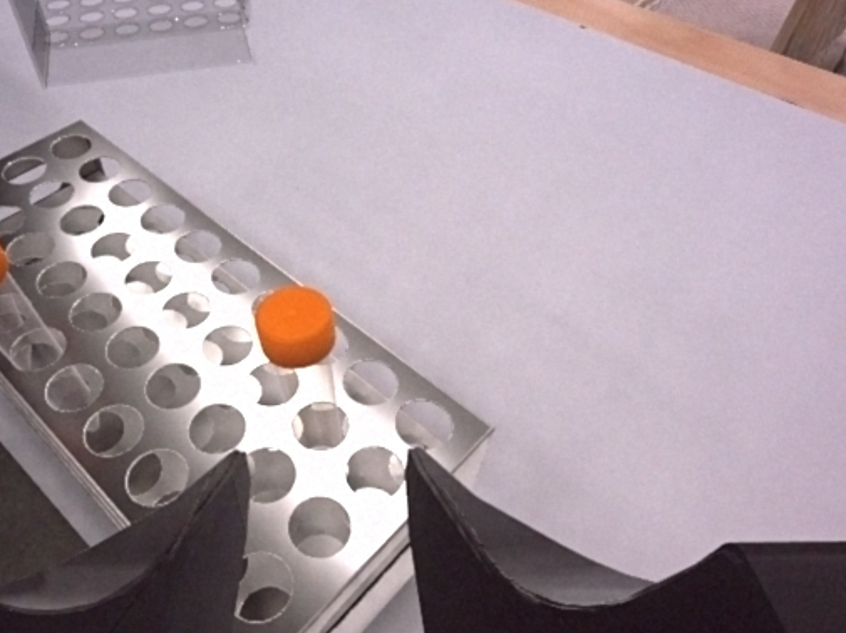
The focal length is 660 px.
* **depth to the clear plastic tube rack at (x=84, y=57):** 485 mm
* **remaining fingertip advance to the clear tube at (x=32, y=350):** 66 mm
* **the clear tube at (x=32, y=350) left/right of gripper:** Left
* **tool tip to the point at (x=109, y=247) along axis:** 161 mm
